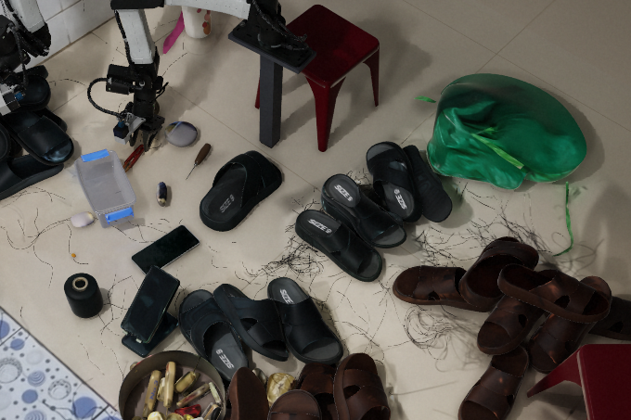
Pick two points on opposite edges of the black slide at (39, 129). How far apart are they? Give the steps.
Real size ≈ 10.6 cm
Edge pixels: (22, 147), (50, 119)
Size in pixels = √((50 - 22)² + (147 - 119)²) = 40 px
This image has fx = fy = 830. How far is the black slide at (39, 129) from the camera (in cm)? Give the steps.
Depth = focal length × real size / size in pixels = 830 × 10.6 / 40 = 219.9 cm
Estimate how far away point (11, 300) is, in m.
2.007
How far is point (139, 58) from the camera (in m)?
2.047
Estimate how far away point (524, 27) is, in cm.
268.0
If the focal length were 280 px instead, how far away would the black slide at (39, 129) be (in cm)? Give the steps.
Depth = focal length × real size / size in pixels = 280 × 10.6 / 40 = 74.2 cm
